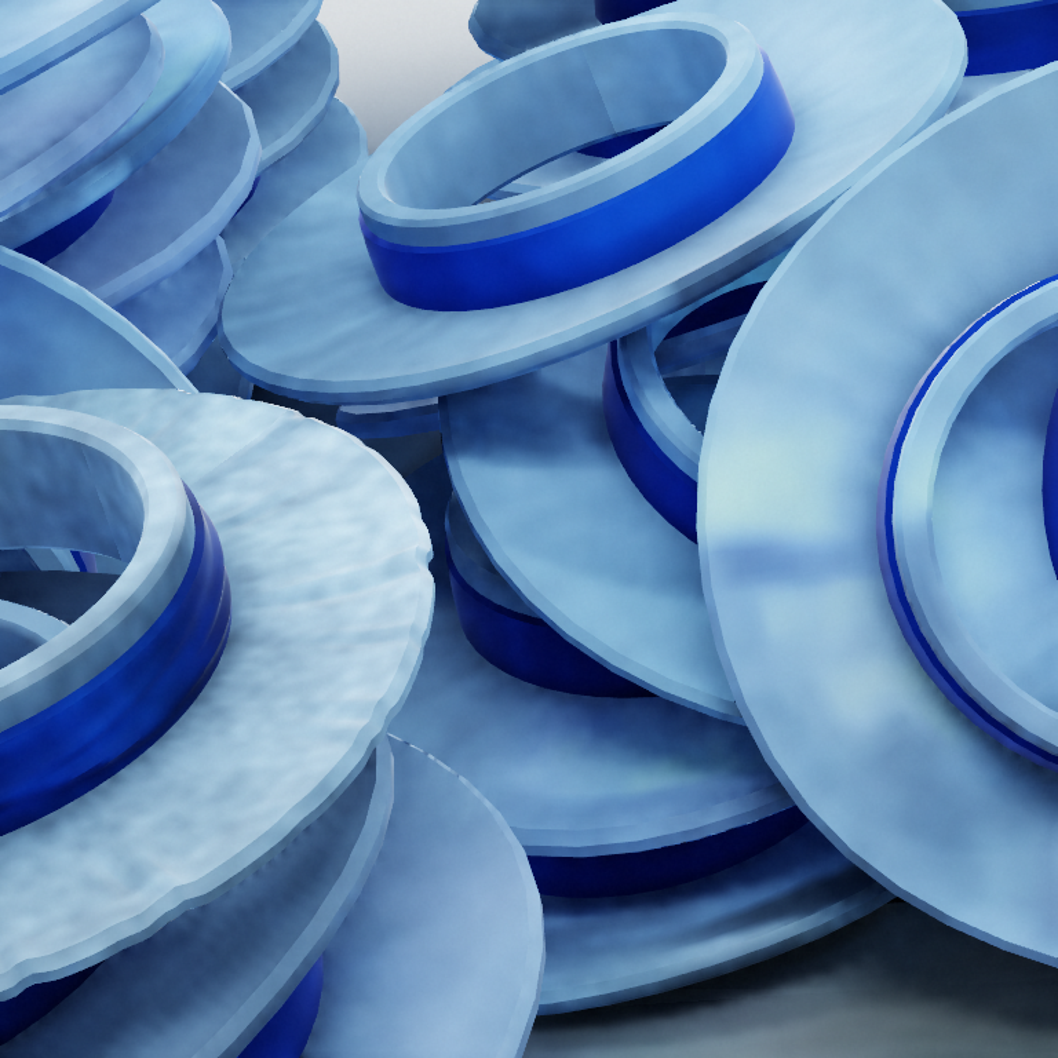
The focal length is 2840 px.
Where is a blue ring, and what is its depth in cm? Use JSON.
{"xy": [427, 272], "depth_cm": 46.5}
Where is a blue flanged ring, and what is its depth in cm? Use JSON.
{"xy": [821, 623], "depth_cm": 41.5}
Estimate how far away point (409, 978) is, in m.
0.350
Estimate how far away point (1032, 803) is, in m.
0.411
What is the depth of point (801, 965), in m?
0.445
